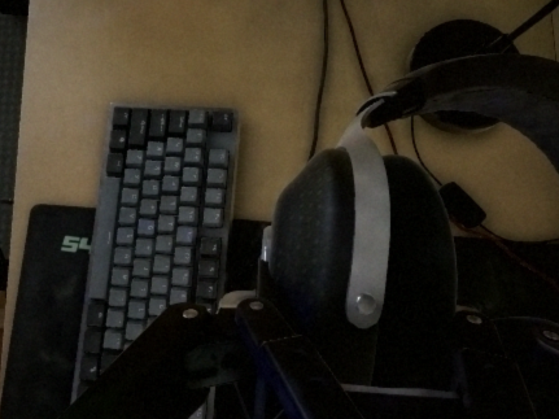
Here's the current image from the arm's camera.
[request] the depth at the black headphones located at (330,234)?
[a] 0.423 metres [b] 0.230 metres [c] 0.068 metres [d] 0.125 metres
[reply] [d] 0.125 metres
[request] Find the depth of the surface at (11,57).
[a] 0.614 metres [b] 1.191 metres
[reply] [b] 1.191 metres
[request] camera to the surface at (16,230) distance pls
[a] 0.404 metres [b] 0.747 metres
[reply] [a] 0.404 metres
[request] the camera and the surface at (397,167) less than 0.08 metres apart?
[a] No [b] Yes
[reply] [a] No
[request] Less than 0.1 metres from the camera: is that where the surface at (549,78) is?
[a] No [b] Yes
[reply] [a] No
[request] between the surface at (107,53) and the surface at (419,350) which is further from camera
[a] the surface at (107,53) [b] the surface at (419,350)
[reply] [a] the surface at (107,53)
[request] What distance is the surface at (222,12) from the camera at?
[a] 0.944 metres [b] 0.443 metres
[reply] [b] 0.443 metres
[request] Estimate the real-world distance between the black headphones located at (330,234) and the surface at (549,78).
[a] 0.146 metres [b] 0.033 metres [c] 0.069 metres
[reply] [a] 0.146 metres
